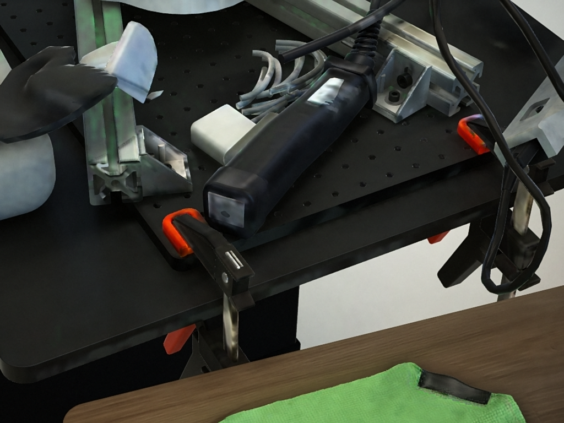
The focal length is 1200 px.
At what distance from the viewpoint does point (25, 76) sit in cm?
88.4

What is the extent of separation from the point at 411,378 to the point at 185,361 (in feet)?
2.42

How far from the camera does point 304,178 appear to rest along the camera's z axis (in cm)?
93.5

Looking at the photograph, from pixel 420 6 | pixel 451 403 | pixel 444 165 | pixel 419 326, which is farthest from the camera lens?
pixel 420 6

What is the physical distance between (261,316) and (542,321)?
35.7 cm

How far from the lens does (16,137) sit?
32.38 inches

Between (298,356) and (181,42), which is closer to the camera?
(298,356)

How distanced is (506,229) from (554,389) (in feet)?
0.55

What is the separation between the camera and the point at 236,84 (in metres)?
1.03

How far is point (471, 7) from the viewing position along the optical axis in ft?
3.84

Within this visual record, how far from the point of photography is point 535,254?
1.972 feet

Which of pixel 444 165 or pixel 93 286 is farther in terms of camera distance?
pixel 444 165

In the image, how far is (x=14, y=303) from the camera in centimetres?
83.7

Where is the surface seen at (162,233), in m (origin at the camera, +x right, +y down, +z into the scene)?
(-0.088, 0.016, 0.880)

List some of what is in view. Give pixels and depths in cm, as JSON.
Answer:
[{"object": "enabling switch", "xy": [268, 150], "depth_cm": 87.5}]

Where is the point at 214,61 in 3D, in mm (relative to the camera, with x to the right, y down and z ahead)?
(-60, -133, 1058)

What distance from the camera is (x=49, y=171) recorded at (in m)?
0.88

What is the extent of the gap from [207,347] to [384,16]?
32.7 cm
